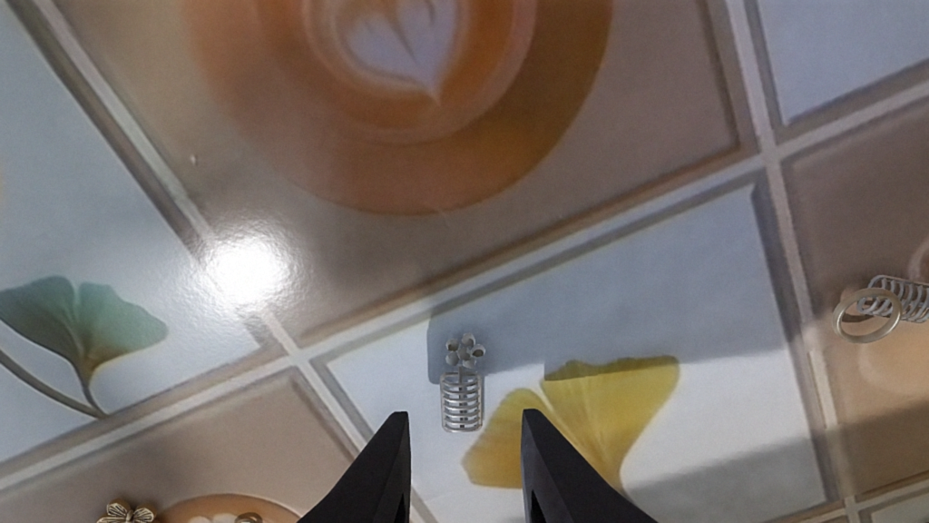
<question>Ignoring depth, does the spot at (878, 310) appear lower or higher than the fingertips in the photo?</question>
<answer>In the photo, the spot at (878, 310) appears higher than the fingertips.</answer>
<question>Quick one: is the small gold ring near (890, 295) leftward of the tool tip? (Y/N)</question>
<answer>N</answer>
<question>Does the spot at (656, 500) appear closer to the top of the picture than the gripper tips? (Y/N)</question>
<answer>N.</answer>
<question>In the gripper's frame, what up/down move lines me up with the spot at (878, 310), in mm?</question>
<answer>You'd move 19 mm up.</answer>
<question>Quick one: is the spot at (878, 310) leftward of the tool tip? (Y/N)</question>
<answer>N</answer>
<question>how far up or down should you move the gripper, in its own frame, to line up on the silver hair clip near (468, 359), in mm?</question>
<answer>I'd say 9 mm up.</answer>
